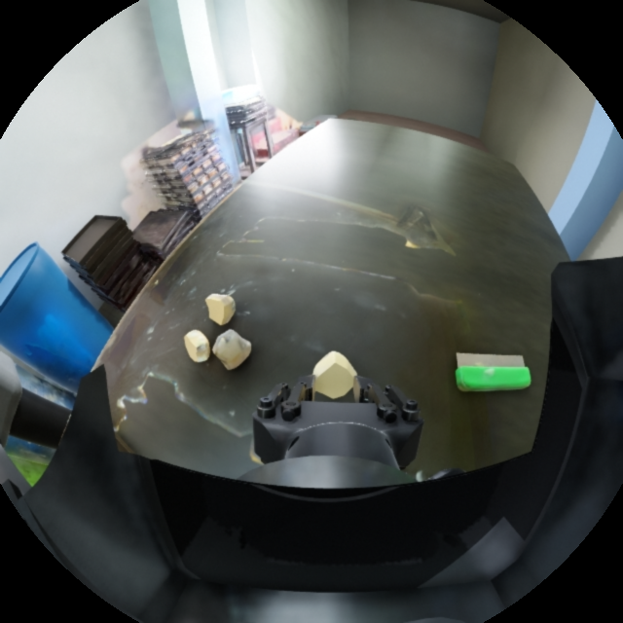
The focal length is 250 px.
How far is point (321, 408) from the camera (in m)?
0.133
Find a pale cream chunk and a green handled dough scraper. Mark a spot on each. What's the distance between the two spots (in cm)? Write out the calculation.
Pale cream chunk: pixel (334, 384), depth ≈ 22.0 cm
Green handled dough scraper: pixel (514, 367), depth ≈ 25.5 cm
Gap across the image ≈ 26.4 cm
Depth gap = 25.5 - 22.0 = 3.5 cm
Distance = √(gap across the image² + depth gap²) = √(26.4² + 3.5²) = 26.6 cm
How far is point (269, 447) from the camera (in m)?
0.108
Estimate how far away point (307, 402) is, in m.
0.141
